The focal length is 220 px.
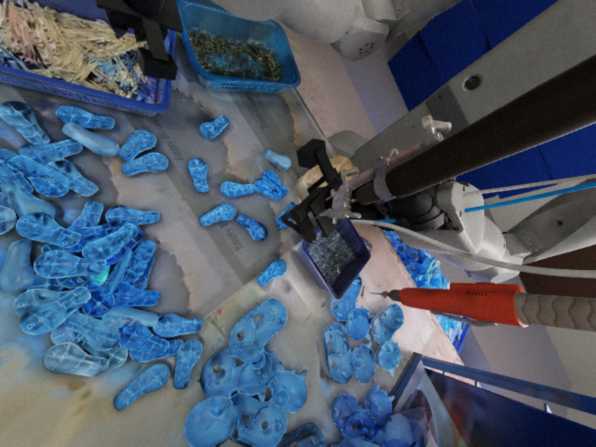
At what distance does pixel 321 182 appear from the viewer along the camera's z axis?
41.8 centimetres

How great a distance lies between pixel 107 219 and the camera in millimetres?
356

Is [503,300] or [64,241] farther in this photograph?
[64,241]

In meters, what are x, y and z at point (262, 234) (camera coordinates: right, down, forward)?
(-0.078, 0.023, 0.474)

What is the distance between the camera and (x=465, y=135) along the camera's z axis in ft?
0.551

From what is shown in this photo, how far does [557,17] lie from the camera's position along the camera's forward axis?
13.06 inches

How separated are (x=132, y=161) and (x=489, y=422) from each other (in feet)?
3.065

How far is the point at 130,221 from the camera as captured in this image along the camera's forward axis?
378 millimetres

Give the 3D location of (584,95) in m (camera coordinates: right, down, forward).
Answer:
(0.162, -0.072, 0.124)

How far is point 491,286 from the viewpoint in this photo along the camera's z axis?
0.276 metres

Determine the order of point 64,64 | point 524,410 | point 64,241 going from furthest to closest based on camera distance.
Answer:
point 524,410 > point 64,64 > point 64,241

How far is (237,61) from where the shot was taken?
0.536m

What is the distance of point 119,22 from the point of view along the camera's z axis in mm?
303

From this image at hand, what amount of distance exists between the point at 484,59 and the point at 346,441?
2.457 ft

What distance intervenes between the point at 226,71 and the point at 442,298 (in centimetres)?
63.6

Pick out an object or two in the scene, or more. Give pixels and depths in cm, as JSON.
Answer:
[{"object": "blue ribbed plastic cover", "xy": [43, 182], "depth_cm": 33.1}, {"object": "smooth blue plastic cover", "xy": [17, 269], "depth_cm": 29.3}]

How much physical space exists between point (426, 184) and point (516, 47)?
0.406 meters

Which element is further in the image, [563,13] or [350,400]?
[350,400]
